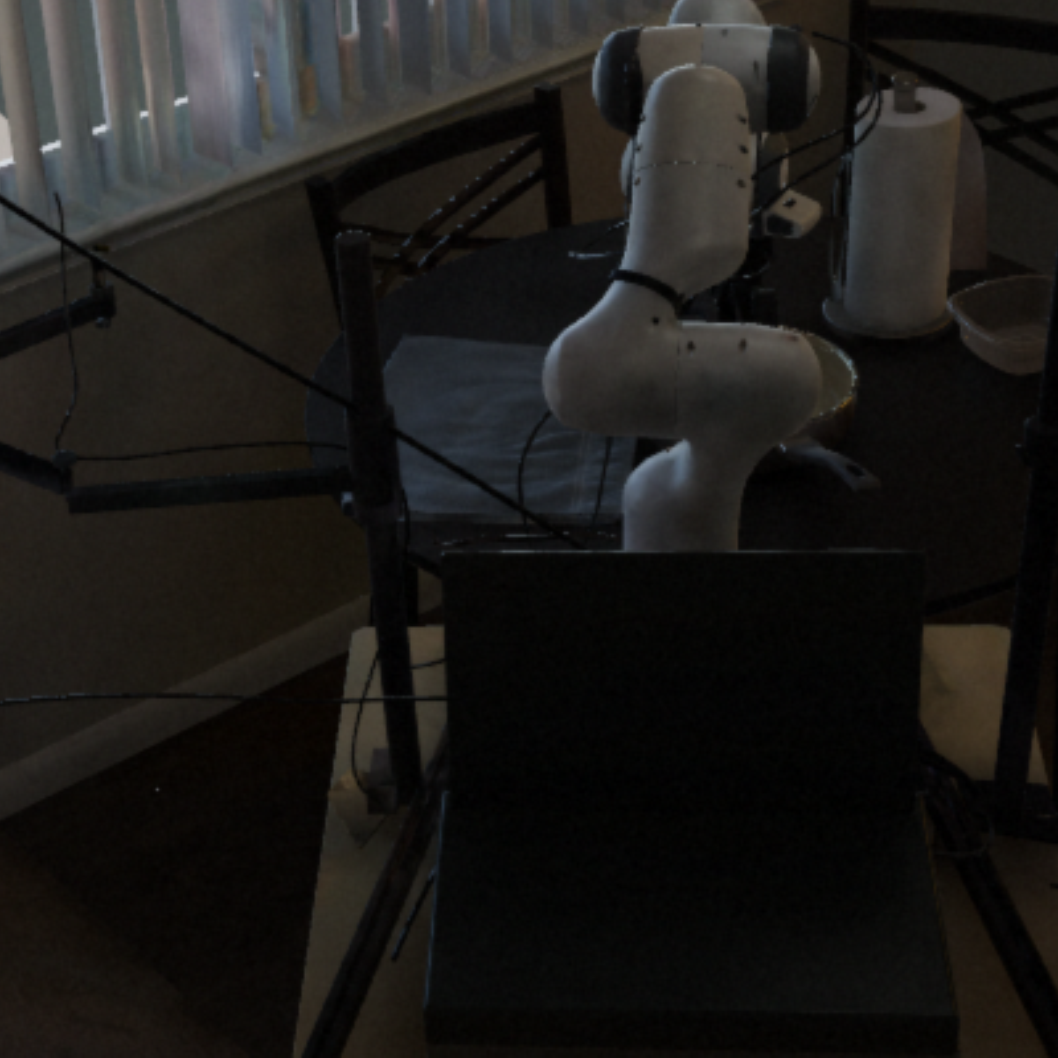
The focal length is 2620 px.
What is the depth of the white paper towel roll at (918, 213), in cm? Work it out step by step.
Physical size ~ 30.2 cm
Edges: (912, 325), (926, 87)
Apparent size = sqrt((926 - 912)**2 + (325 - 87)**2) = 238 px
Distance from the camera = focal length * physical size / apparent size = 2620 * 30.2 / 238 = 332.5 cm
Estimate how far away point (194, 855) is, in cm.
377.1
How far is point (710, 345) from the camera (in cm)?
241.3
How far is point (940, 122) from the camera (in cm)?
324.9
